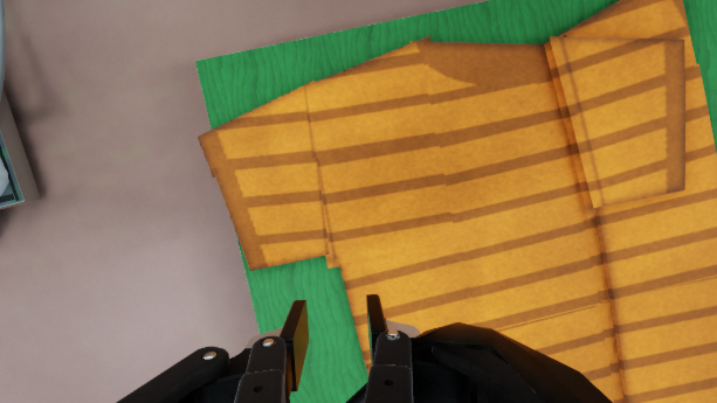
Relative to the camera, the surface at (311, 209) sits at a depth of 21.8 cm.
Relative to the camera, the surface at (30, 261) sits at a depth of 29.2 cm.
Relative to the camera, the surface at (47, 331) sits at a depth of 30.1 cm.
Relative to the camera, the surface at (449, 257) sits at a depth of 22.7 cm.
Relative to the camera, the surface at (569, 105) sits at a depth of 21.1 cm.
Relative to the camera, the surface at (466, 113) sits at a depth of 21.5 cm.
